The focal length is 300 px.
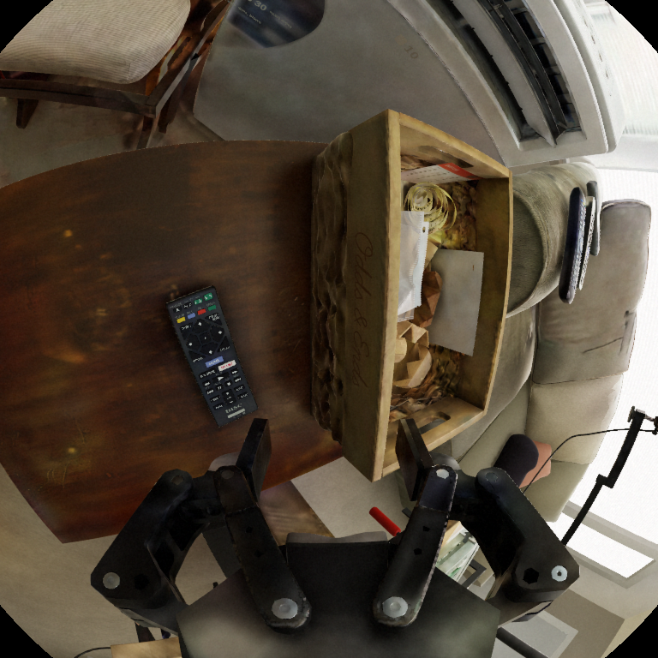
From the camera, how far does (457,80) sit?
0.800ft

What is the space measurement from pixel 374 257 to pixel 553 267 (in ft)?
1.18

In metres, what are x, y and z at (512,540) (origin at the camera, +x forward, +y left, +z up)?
(0.065, -0.059, -0.068)

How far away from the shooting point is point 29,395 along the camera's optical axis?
169mm

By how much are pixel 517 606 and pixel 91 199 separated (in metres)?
0.33

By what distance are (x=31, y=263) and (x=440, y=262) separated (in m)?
0.44

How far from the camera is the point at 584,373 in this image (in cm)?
88.3

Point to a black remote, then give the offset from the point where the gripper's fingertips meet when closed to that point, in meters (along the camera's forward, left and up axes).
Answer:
(225,403), offset (0.114, 0.100, -0.019)

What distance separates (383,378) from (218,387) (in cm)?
14.7

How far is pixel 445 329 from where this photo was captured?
0.36m

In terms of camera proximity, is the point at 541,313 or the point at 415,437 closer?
the point at 415,437

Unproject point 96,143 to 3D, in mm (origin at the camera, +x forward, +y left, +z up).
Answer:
(499, 615, 490)

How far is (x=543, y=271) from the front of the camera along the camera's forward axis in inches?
14.23

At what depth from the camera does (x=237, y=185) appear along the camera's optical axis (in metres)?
0.24

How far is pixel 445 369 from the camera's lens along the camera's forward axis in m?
0.38

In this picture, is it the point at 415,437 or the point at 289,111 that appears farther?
the point at 289,111

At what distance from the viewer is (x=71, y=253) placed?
0.17m

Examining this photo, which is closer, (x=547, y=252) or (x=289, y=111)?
(x=547, y=252)
